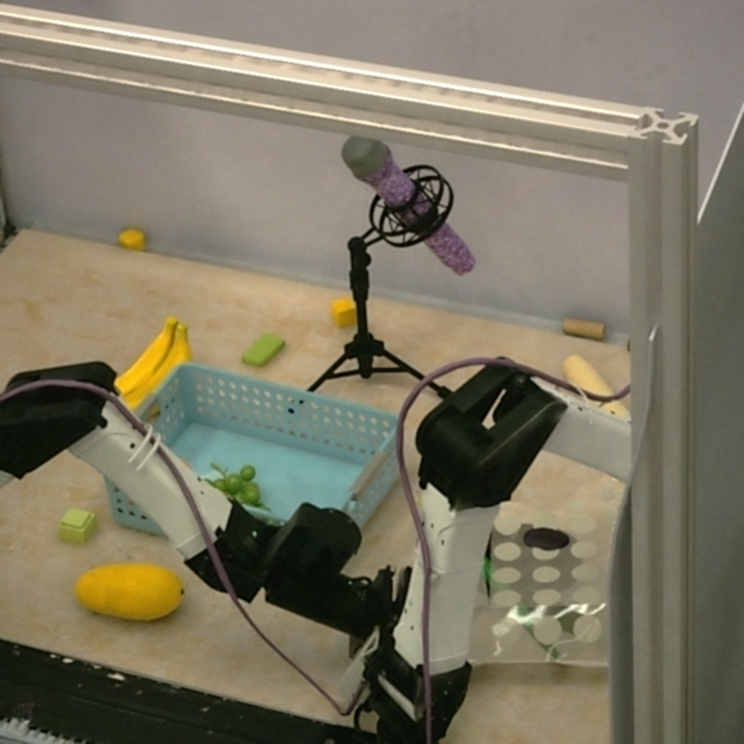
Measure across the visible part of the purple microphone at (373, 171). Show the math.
Actual size ≈ 4.4 cm
Endpoints: (361, 181), (393, 158)
Apparent size = √((393 − 361)² + (181 − 158)²) = 39 px
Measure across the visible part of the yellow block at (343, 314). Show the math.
Actual size ≈ 3.5 cm
Endpoints: (340, 299), (347, 326)
Apparent size = √((347 − 340)² + (326 − 299)²) = 28 px
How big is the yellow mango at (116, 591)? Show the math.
Actual size ≈ 12.2 cm
Endpoints: (74, 591), (185, 591)
Apparent size = 185 − 74 = 111 px
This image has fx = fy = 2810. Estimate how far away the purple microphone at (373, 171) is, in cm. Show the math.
Depth = focal length × actual size ÷ apparent size = 2810 × 4.4 ÷ 39 = 317.0 cm
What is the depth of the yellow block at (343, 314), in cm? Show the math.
Depth = focal length × actual size ÷ apparent size = 2810 × 3.5 ÷ 28 = 351.2 cm
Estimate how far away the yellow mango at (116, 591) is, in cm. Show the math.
Depth = focal length × actual size ÷ apparent size = 2810 × 12.2 ÷ 111 = 308.8 cm
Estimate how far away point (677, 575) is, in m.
2.16
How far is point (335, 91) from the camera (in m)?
2.01
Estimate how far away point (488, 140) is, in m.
2.00
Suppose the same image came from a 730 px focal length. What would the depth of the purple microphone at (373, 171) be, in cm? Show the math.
Depth = focal length × actual size ÷ apparent size = 730 × 4.4 ÷ 39 = 82.4 cm
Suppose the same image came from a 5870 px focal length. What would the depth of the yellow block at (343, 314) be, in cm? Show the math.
Depth = focal length × actual size ÷ apparent size = 5870 × 3.5 ÷ 28 = 733.8 cm
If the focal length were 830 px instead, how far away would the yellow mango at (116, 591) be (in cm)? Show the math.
Depth = focal length × actual size ÷ apparent size = 830 × 12.2 ÷ 111 = 91.2 cm
